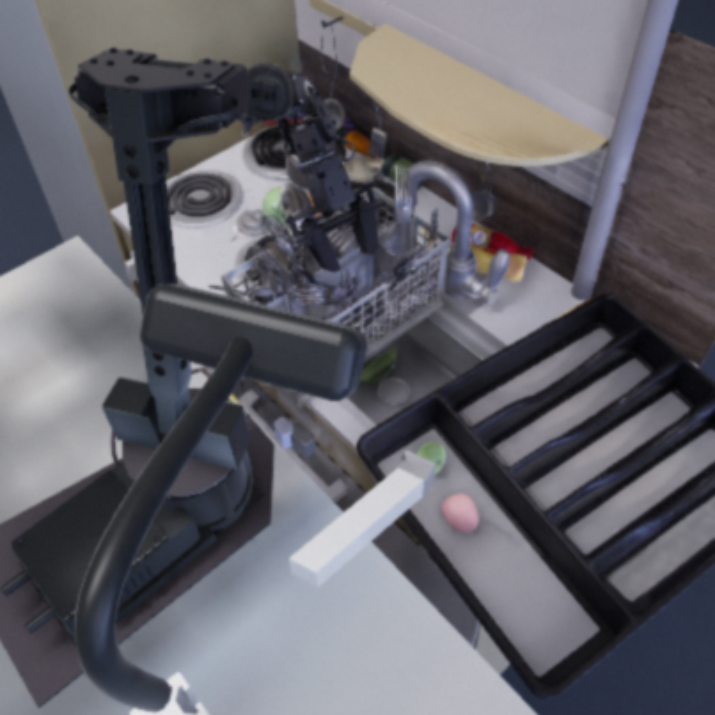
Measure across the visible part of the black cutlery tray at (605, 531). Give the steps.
Physical span ≈ 30.7 cm
Edge pixels: (498, 351), (680, 594)
Span in pixels = √((680 − 498)² + (594 − 351)²) = 304 px
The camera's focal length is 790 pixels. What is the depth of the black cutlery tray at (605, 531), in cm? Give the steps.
Depth = focal length × physical span / span in pixels = 790 × 30.7 / 304 = 79.8 cm
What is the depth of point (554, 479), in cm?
84.3
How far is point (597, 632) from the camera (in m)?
0.735
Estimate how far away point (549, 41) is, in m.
0.864
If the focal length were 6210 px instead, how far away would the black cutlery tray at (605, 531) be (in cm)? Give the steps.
Depth = focal length × physical span / span in pixels = 6210 × 30.7 / 304 = 627.1 cm
